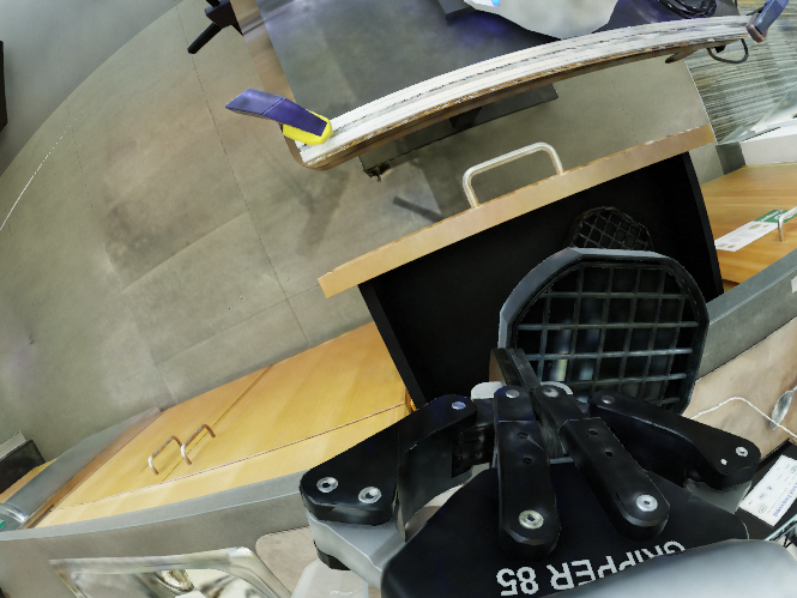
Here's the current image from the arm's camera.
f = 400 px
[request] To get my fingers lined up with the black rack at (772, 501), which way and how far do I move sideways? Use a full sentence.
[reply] Laterally, the black rack at (772, 501) lies away from the gripper tips by 33.8 cm to the right.
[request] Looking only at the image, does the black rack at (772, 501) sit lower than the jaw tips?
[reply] Yes.
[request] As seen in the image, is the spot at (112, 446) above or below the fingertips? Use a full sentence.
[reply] In the image, the spot at (112, 446) is below the fingertips.
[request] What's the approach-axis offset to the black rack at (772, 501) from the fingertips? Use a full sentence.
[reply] Looking down the gripper's axis, the fingertips are behind the black rack at (772, 501) by 5.0 cm.
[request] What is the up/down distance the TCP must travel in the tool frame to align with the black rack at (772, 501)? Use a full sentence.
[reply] In the end effector's frame, the black rack at (772, 501)'s up/down displacement from the approach line is 19.8 cm down.
